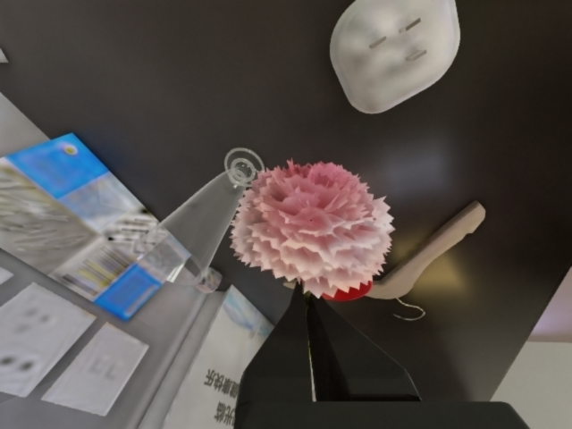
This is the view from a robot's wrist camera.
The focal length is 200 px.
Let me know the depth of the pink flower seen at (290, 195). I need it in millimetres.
65
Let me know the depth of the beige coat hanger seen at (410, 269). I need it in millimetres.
293
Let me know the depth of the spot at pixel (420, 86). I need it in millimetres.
111
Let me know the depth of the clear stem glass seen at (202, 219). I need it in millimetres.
141
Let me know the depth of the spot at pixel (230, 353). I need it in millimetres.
383
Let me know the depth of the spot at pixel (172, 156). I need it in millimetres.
255
